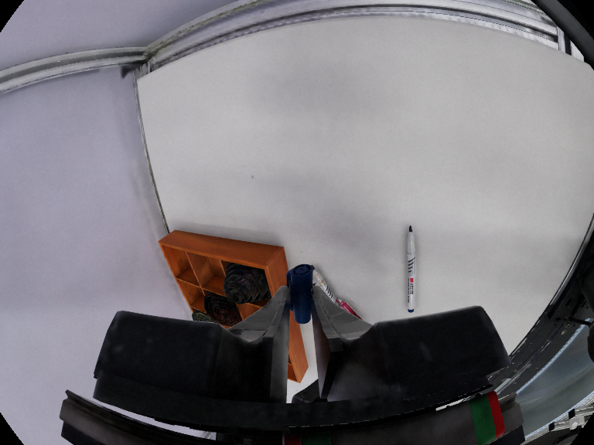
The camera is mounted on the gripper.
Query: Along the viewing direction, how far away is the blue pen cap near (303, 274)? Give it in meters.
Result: about 0.126 m
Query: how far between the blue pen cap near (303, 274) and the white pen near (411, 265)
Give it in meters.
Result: about 0.195 m
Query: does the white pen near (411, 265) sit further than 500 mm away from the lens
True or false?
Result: false
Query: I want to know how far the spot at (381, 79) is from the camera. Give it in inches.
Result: about 7.8 in
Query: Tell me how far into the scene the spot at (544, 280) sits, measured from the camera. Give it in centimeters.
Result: about 19.5 cm
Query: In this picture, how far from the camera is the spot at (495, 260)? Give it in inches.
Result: about 8.8 in
